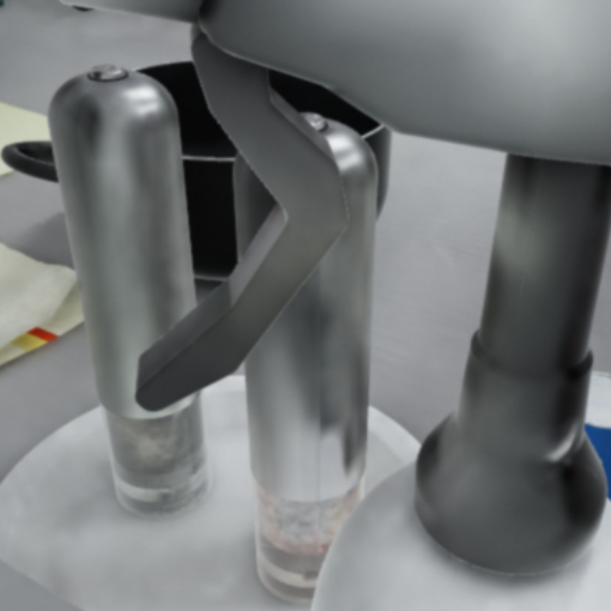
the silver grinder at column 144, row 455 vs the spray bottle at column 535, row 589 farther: silver grinder
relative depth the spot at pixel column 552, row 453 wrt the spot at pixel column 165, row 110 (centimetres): -15.0
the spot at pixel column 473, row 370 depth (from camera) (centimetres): 18.4
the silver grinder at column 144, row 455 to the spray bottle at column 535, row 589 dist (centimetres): 24.7
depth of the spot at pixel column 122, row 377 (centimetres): 37.9
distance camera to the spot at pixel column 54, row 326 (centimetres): 57.9
